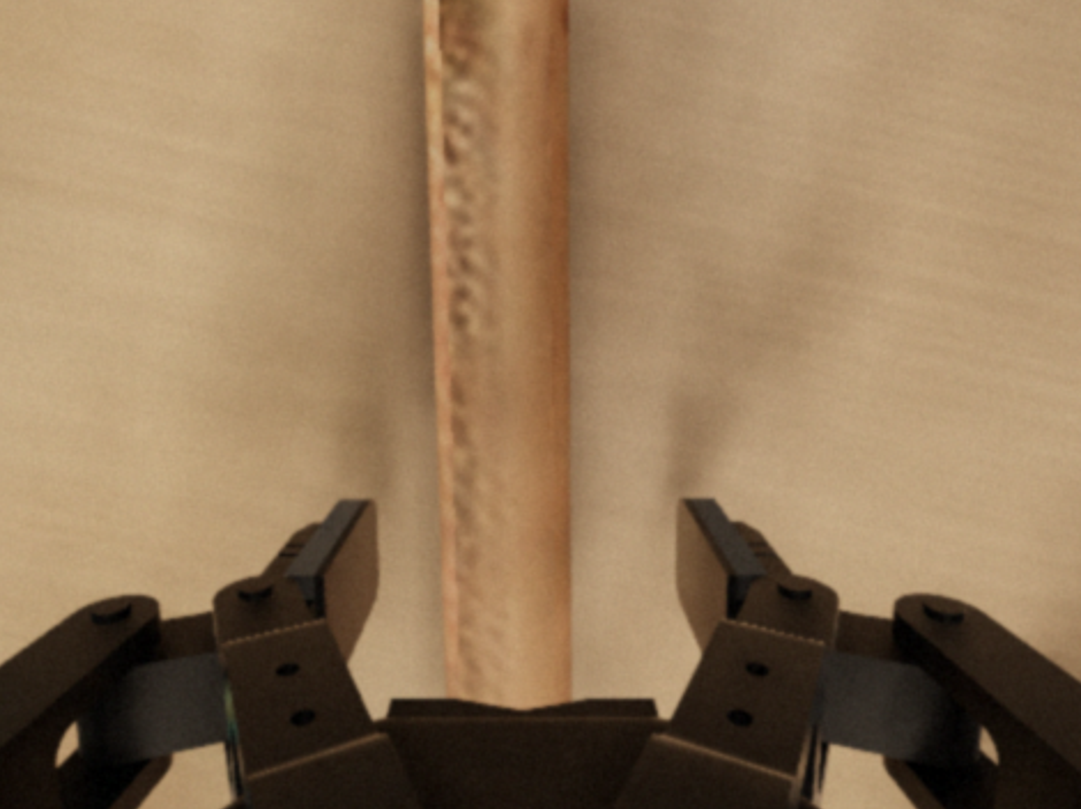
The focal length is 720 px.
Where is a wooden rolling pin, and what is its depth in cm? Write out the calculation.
Position in the image: (516, 272)
Edges: (432, 313), (569, 309)
Apparent span = sqrt((569 - 432)^2 + (313 - 309)^2) = 137 px
True span ≈ 2.7 cm
Distance = focal length * true span / apparent span = 720 * 2.7 / 137 = 14.2 cm
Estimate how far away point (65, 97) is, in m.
0.157
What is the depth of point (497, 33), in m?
0.128
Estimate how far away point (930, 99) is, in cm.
15.7
